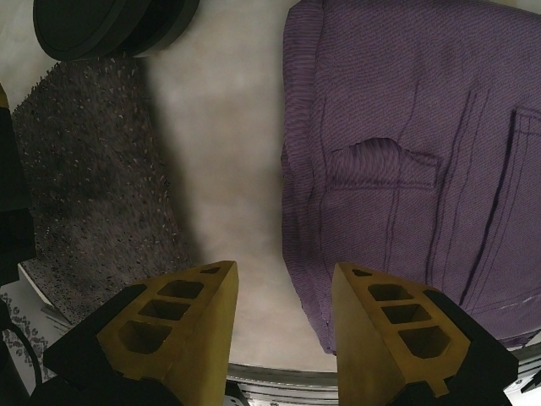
Say the depth of the spot at pixel (451, 69). (Unit: m) Digits only.
0.075
what depth is the spot at pixel (355, 169) at
(Unit: m) Digits only.
0.103
Work out which of the spot at pixel (413, 128) and the spot at pixel (501, 309) is closer to the camera.
spot at pixel (413, 128)
Depth-wise, which is further back, the spot at pixel (207, 68) or the spot at pixel (266, 226)?
spot at pixel (266, 226)
how far away is the spot at pixel (105, 194) from the camera in this shot
(Unit: m) Digits only.
0.109
Q: distance between the spot at pixel (413, 128) and the spot at pixel (501, 309)? (Unit: m) Digits only.
0.152
